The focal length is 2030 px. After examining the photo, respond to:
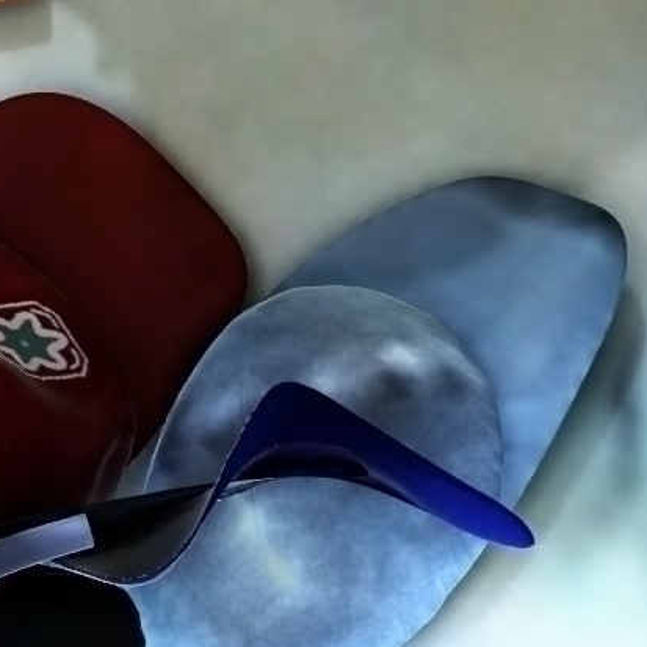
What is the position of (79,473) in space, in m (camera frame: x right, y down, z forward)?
(-0.103, 0.063, 0.857)

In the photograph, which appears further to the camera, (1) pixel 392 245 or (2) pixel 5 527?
(1) pixel 392 245

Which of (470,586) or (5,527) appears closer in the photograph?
(5,527)

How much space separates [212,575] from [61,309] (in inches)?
5.63

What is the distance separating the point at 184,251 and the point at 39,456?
5.26 inches

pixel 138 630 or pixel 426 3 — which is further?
pixel 426 3

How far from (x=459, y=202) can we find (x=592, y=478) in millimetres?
139

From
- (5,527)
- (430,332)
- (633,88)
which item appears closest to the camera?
(5,527)

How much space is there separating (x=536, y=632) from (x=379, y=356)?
149 mm

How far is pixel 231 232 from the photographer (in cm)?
93.2

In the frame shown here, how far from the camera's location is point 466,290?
89.4cm

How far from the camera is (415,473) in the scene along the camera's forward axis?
83.0 centimetres

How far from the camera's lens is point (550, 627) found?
90.2 centimetres

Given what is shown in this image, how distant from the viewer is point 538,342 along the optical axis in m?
0.884

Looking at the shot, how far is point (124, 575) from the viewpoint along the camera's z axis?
801 millimetres

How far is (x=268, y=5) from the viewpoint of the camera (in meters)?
0.956

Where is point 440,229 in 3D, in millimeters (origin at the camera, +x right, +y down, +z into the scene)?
(53, -43, 918)

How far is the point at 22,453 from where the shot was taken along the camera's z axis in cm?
83.5

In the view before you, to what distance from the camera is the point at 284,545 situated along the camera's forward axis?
0.865 meters

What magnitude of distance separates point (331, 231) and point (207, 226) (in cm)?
5.7

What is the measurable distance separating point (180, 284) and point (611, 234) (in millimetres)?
195

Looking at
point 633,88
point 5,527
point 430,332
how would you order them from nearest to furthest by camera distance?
point 5,527 → point 430,332 → point 633,88

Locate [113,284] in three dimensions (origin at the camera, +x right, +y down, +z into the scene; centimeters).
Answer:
(-9.5, -1.8, 92.0)
